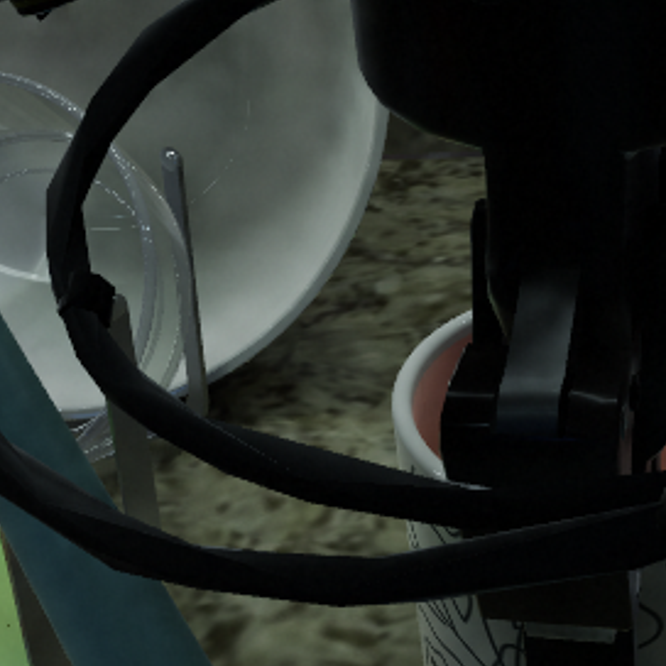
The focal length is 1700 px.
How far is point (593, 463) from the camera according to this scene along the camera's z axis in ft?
0.800

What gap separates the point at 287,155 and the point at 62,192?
428 millimetres

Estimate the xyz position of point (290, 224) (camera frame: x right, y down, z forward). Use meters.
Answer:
(-0.014, -0.037, 0.585)

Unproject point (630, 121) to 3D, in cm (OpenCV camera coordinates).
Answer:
(4.4, -3.1, 25.0)

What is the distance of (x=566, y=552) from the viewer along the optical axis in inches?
4.85

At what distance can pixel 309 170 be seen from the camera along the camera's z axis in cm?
58.5

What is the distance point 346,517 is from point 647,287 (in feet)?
0.771

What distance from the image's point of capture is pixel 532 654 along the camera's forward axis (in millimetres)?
325

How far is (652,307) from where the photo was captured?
28.3 cm

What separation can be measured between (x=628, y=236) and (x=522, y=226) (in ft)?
0.061

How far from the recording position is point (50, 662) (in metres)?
0.375

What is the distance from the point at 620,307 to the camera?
0.869 feet

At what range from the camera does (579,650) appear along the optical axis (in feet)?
1.056

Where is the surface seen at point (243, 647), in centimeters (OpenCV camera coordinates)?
(-2.4, 8.5, 45.7)

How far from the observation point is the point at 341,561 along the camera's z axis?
13.2 cm
